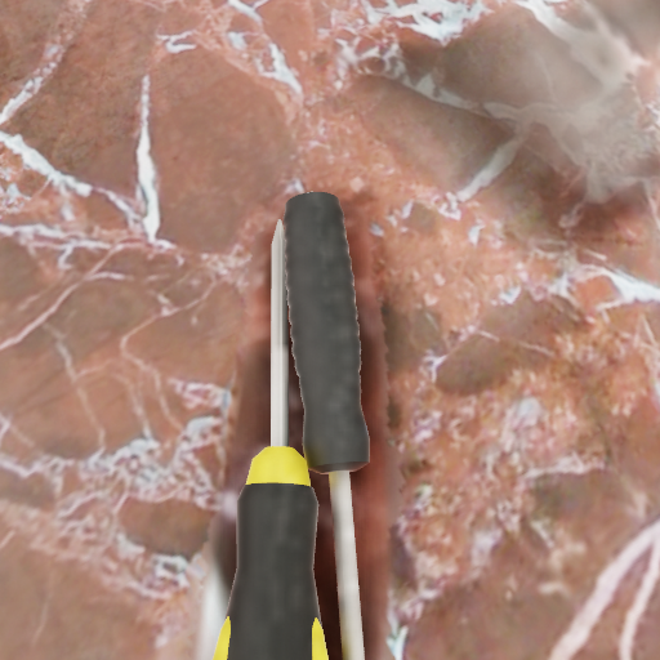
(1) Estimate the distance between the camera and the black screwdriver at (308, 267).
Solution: It's about 19.6 centimeters away.
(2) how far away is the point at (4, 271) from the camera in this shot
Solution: About 22.3 centimeters from the camera.
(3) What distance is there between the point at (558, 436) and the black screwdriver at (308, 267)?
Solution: Close to 8.3 centimeters.
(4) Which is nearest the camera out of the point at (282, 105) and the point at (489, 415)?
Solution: The point at (489, 415) is in front.
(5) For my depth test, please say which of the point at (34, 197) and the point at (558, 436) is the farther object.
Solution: The point at (34, 197) is farther.
